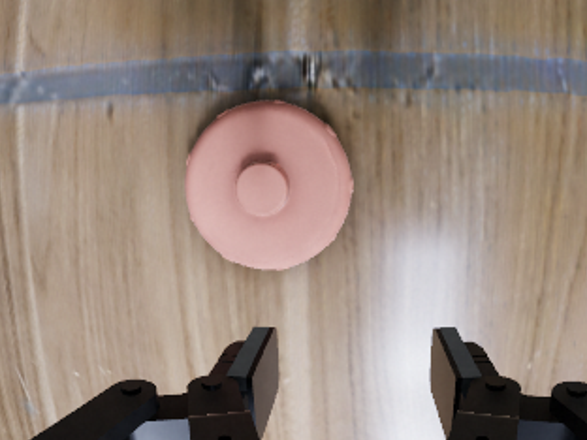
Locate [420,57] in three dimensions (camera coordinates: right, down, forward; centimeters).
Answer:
(6.4, -8.4, 24.6)

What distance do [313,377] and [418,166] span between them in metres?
0.13

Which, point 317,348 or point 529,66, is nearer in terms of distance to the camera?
point 529,66

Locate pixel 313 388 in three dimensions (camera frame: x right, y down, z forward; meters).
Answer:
(0.010, 0.097, 0.283)

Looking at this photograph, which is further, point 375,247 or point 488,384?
point 375,247

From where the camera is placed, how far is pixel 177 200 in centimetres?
27.4

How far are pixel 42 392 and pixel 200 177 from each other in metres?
0.20

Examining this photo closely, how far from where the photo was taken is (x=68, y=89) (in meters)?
0.27

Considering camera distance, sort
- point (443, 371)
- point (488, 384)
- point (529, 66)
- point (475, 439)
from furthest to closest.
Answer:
point (529, 66) → point (443, 371) → point (488, 384) → point (475, 439)

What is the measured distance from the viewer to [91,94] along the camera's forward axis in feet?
0.89

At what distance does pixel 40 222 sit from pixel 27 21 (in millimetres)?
123

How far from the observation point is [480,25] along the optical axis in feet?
0.79

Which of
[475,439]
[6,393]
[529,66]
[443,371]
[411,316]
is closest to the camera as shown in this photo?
[475,439]

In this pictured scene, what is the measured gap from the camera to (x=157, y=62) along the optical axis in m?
0.26

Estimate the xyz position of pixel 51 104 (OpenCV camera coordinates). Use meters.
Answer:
(-0.145, -0.066, 0.275)

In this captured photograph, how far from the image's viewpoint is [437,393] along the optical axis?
0.14m

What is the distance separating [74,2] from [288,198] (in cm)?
17.4

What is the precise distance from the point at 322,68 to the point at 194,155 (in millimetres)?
79

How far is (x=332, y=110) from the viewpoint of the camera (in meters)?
0.26

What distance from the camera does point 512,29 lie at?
9.34 inches

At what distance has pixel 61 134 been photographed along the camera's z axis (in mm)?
277

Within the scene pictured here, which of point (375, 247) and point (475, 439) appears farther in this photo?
point (375, 247)

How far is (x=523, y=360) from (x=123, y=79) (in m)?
0.28
